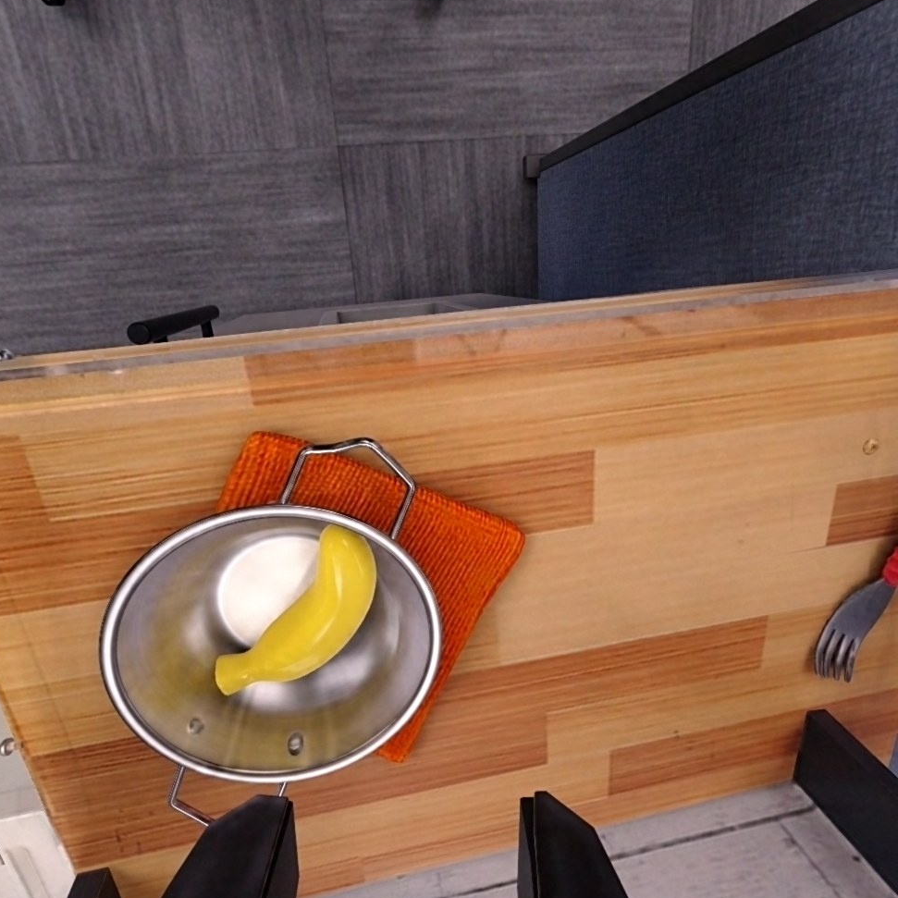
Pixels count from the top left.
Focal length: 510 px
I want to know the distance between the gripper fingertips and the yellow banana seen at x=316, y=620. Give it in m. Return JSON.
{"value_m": 0.077}
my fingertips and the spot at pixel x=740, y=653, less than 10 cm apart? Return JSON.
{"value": false}
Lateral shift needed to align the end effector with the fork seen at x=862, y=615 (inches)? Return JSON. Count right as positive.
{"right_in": 8.1}
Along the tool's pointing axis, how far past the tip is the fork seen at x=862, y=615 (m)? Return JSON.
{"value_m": 0.138}
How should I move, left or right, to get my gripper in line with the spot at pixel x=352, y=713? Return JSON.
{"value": "left"}
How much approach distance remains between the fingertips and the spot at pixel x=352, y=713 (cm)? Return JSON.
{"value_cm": 8.0}
